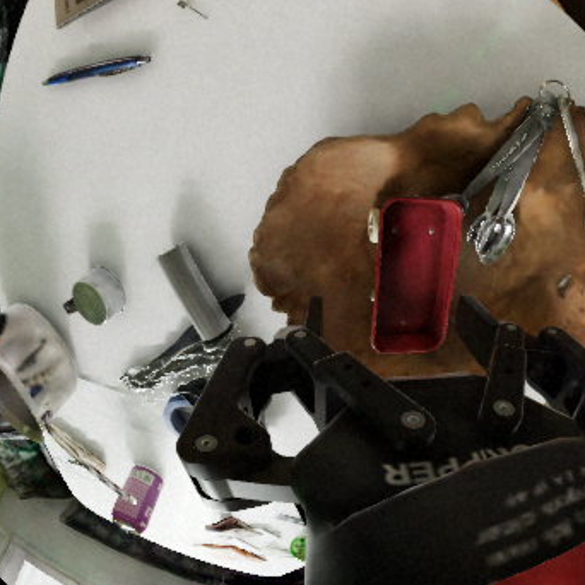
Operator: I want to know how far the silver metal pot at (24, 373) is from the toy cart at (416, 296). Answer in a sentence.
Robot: The segment joining the silver metal pot at (24, 373) and the toy cart at (416, 296) has a length of 41.5 centimetres.
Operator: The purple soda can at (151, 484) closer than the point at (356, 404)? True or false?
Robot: false
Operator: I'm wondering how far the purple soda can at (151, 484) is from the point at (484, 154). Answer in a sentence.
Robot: The Euclidean distance from the point at (484, 154) to the purple soda can at (151, 484) measures 63.0 centimetres.
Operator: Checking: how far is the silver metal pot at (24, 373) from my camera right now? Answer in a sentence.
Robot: The estimated depth of the silver metal pot at (24, 373) from the camera is 27.1 centimetres.
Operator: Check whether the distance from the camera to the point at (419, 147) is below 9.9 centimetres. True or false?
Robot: false
